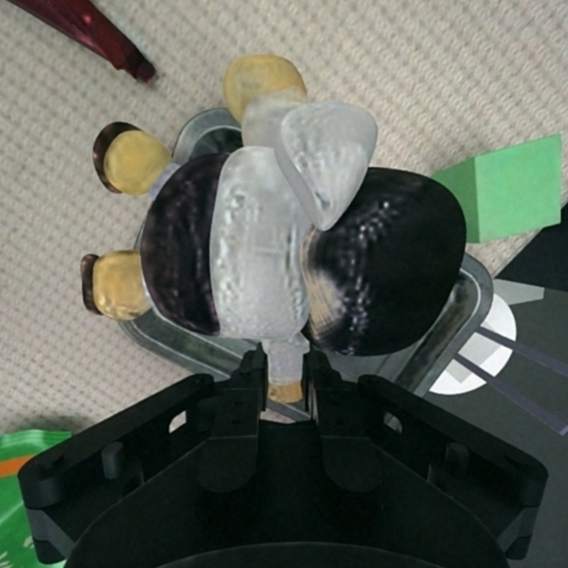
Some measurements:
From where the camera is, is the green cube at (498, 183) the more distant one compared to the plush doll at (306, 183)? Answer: Yes.
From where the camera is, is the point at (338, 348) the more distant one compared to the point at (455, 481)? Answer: Yes.
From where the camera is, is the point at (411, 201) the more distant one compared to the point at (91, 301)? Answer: No.
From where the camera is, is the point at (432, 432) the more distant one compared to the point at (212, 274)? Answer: No.
